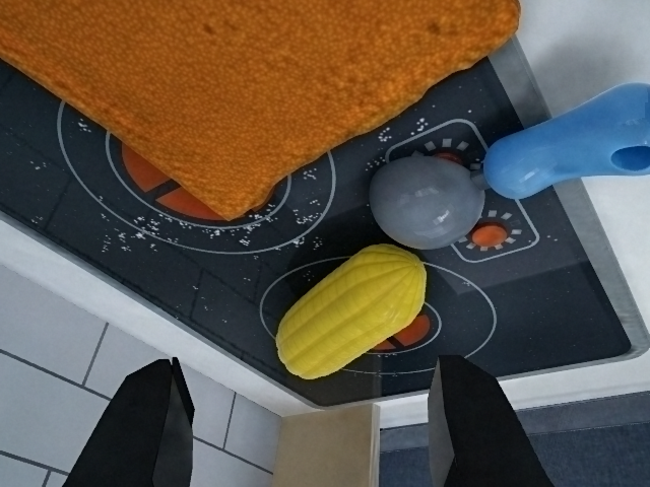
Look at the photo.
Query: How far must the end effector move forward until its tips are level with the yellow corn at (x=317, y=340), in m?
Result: Estimated 0.055 m.
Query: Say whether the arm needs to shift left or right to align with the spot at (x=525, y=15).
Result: Hmm, right.
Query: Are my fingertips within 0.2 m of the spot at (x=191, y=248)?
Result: yes
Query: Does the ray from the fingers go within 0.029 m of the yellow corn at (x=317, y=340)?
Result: no
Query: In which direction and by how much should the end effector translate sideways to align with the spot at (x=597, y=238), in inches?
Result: It's 3.8 in right.
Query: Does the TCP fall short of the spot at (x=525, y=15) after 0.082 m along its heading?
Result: no
